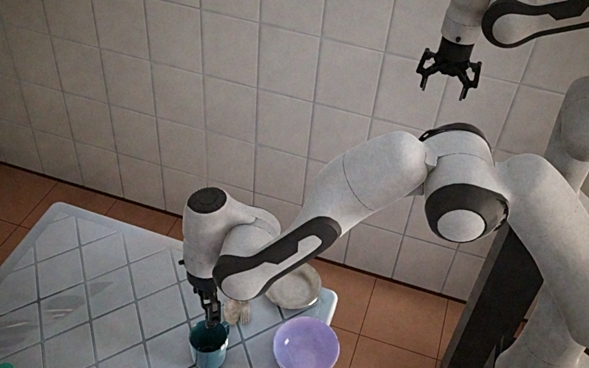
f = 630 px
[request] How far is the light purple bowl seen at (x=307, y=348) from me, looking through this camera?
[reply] About 1.47m.
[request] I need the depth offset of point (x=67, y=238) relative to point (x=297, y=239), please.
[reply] Just about 0.62m.
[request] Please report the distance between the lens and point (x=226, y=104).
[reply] Somewhere near 2.27m.
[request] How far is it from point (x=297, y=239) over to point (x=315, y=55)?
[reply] It's about 1.12m.
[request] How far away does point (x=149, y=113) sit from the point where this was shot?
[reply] The depth is 2.43m.
